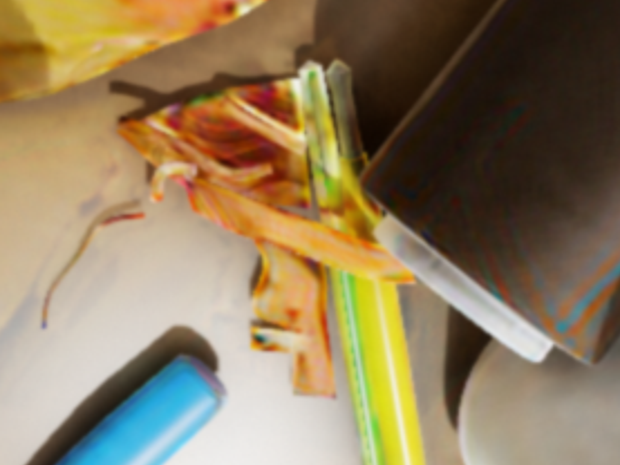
Seen from the camera, the orange snippets @ 227,162 lie at a depth of 0.168 m.
The distance from the camera to the green yellow rod @ 363,399 comes out to 0.190 m.
Weighing the surface at 556,300 against the surface at 392,311 for camera distance, the nearer is the surface at 556,300.
The photo places the flat orange snippet @ 287,280 at a depth of 0.179 m.
